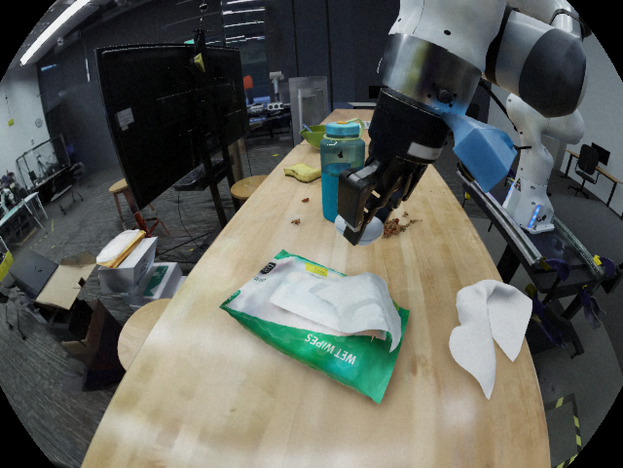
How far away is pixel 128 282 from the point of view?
120.8cm

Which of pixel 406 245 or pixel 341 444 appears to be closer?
pixel 341 444

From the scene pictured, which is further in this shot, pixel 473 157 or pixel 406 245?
pixel 406 245

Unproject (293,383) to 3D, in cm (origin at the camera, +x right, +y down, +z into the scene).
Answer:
(-2.2, 18.1, 24.9)

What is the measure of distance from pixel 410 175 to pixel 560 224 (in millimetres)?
759

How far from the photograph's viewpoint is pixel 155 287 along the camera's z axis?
1.341m

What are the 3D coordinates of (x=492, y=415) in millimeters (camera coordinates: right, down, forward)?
(220, 222, 170)

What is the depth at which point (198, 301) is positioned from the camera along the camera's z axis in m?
0.359

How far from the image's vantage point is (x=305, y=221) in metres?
0.538

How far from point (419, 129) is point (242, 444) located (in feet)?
1.169

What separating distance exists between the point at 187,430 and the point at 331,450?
169mm

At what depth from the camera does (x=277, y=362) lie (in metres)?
0.274

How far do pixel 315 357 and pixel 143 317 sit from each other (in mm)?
787

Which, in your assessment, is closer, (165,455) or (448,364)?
(165,455)

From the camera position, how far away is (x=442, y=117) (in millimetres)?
153

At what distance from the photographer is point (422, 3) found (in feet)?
0.331

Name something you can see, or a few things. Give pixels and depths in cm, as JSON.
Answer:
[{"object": "white tissue", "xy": [497, 316], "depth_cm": 28.1}, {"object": "yellow sponge", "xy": [306, 171], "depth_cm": 72.1}, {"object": "wet wipe", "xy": [355, 305], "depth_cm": 25.6}]

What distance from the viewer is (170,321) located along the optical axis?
324mm
